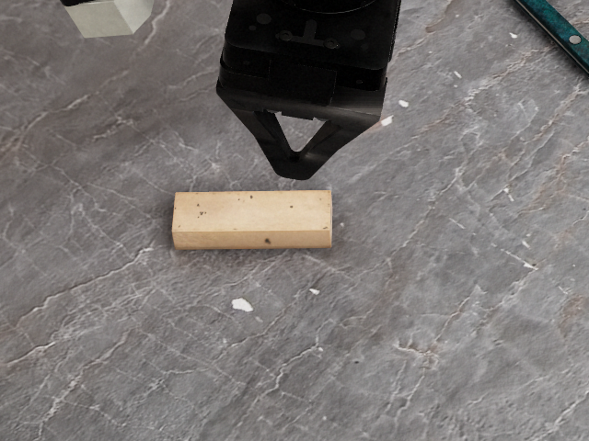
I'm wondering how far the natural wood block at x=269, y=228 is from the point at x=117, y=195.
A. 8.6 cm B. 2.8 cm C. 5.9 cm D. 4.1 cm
A. 8.6 cm
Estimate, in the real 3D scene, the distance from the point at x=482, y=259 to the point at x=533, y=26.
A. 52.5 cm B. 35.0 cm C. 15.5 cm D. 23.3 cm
C. 15.5 cm
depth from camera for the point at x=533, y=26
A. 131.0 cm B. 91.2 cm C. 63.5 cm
B. 91.2 cm
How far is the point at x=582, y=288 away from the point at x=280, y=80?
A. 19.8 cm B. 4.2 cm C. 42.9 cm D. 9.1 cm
A. 19.8 cm
